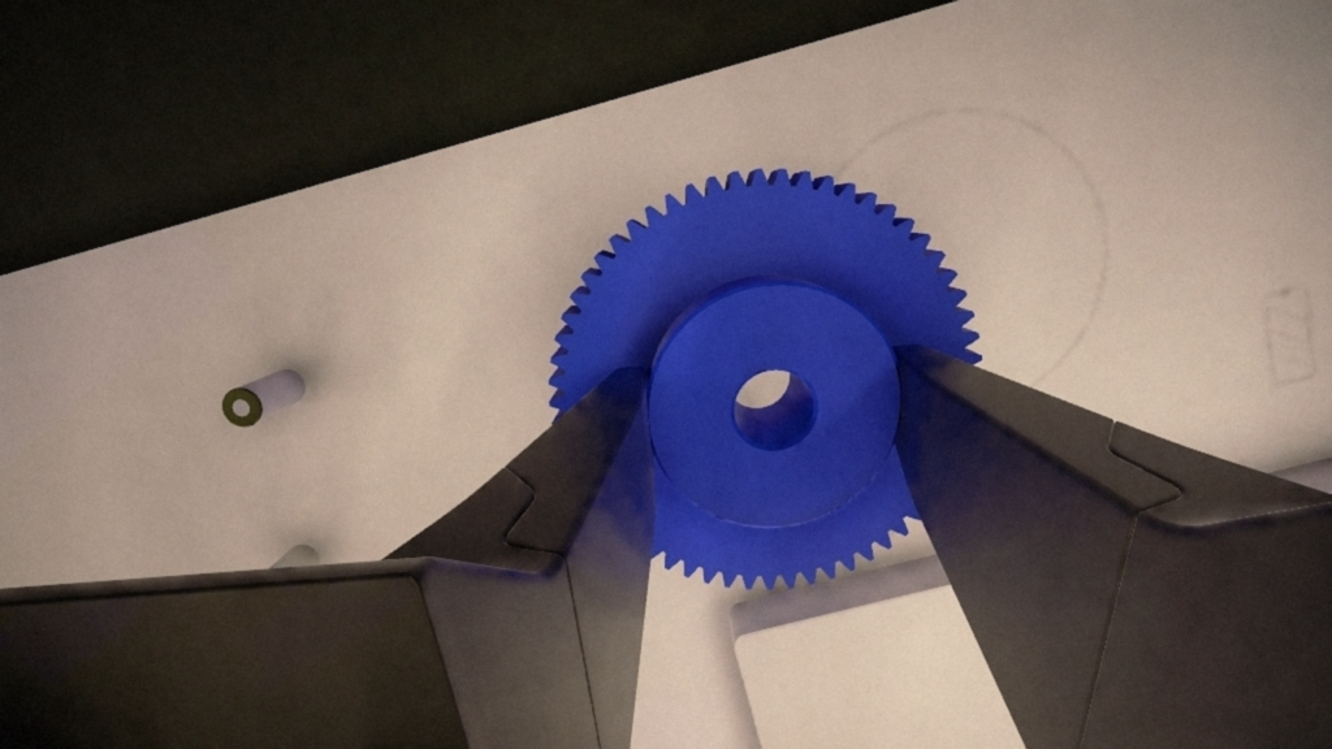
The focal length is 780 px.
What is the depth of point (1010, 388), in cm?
8.6
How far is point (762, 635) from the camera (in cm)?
16.4
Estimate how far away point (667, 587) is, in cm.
17.6
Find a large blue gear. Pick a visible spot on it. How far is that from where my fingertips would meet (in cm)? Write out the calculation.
Where the fingertips would meet: at (751, 393), depth ~ 11.1 cm
Large blue gear: at (795, 246), depth ~ 10.8 cm
Forward = object depth - fingertip depth = 10.8 - 11.1 = -0.3 cm
Right of the fingertips ~ 0.6 cm
Down from the fingertips ~ -2.0 cm
Straight-line distance = sqrt(forward**2 + right**2 + down**2) = sqrt((-0.3)**2 + 0.6**2 + (-2.0)**2) = 2.1 cm
